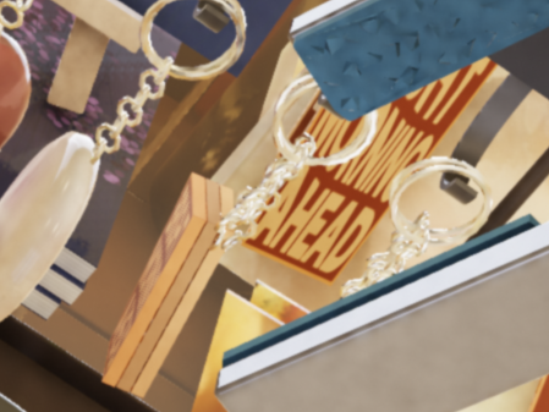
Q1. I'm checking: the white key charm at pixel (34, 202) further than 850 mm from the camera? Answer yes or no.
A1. No.

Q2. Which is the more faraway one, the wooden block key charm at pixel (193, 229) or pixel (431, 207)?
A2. pixel (431, 207)

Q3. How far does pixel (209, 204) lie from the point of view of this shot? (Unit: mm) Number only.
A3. 648

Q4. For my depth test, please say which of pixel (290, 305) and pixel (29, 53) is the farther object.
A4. pixel (29, 53)

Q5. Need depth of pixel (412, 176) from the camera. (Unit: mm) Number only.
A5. 625

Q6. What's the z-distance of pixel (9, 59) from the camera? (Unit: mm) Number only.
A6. 635

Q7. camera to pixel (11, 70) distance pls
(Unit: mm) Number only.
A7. 637

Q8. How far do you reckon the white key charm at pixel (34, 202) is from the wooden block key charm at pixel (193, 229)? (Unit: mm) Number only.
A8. 34

